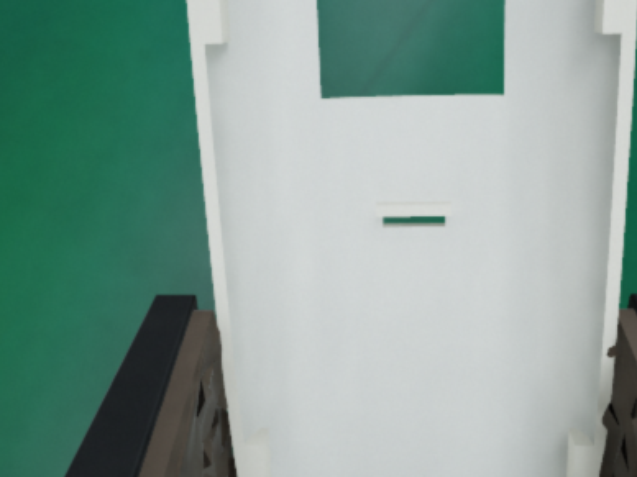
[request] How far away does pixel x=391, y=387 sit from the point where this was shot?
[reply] 92 mm
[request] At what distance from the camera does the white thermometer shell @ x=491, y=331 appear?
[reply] 89 mm
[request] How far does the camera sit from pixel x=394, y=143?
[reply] 85 mm
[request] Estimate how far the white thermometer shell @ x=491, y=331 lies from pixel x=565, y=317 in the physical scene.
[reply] 9 mm
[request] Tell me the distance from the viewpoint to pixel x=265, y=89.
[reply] 82 mm
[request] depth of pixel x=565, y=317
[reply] 84 mm
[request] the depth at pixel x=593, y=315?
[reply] 80 mm
